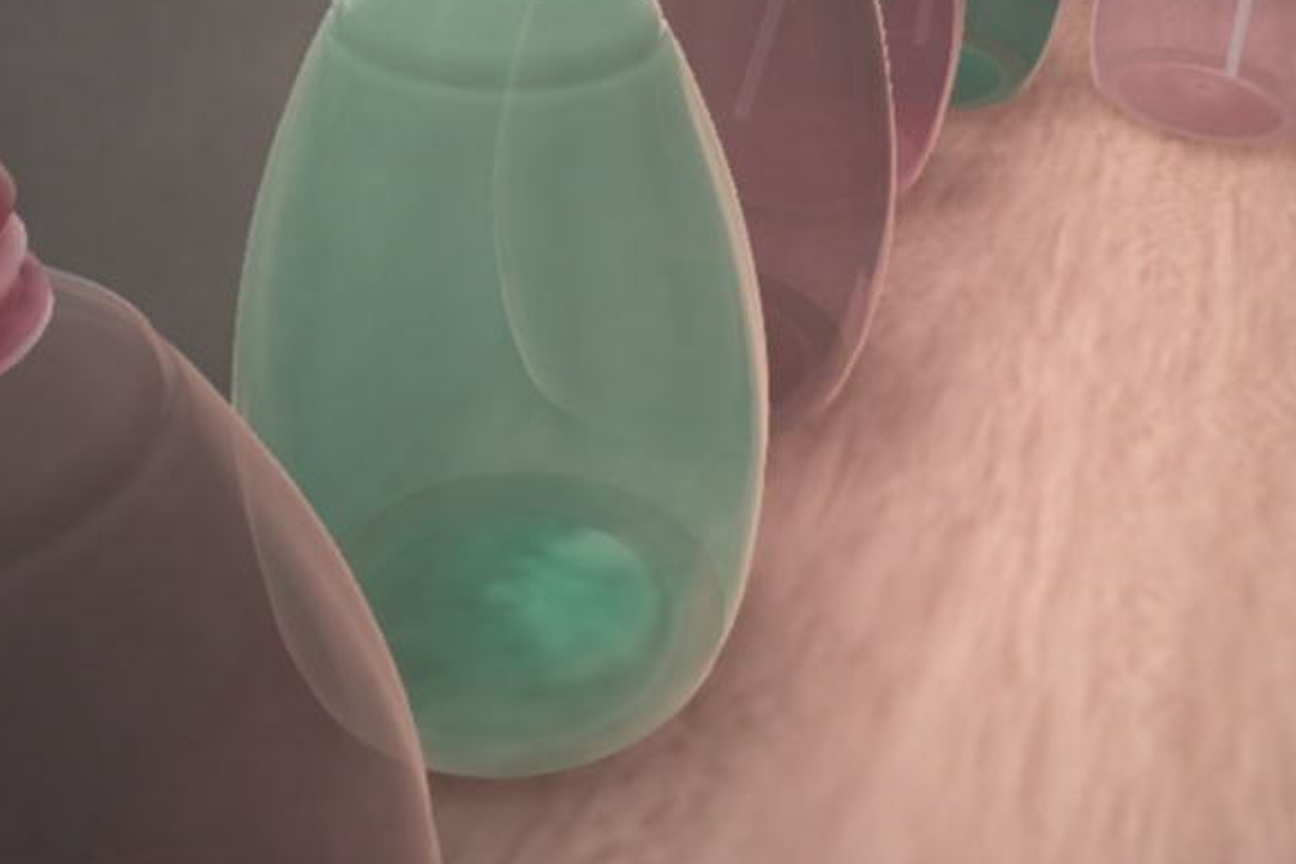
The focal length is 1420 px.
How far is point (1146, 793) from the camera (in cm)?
23.5
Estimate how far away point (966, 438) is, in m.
0.308
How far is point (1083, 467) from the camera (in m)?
0.304
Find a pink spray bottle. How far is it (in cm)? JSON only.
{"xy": [1247, 41], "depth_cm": 41.3}
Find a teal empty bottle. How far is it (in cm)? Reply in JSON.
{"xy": [461, 384], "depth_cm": 18.2}
